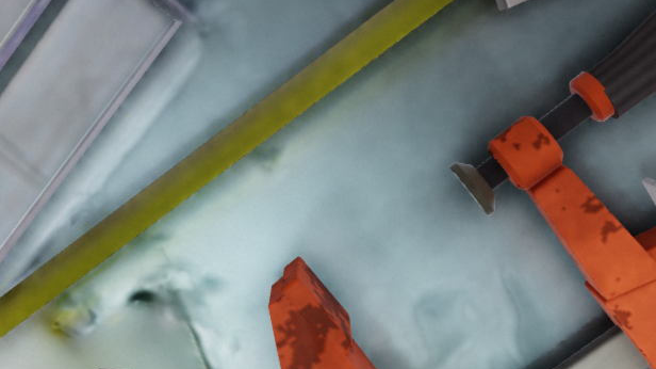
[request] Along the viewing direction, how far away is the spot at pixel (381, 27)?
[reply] 19.8 cm
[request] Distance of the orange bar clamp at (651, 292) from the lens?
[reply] 19.6 cm
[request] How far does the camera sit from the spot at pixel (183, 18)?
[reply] 20.4 cm
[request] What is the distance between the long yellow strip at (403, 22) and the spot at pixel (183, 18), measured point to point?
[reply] 6.1 cm
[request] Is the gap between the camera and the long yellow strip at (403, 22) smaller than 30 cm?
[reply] Yes
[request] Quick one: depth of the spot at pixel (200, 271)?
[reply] 21.7 cm
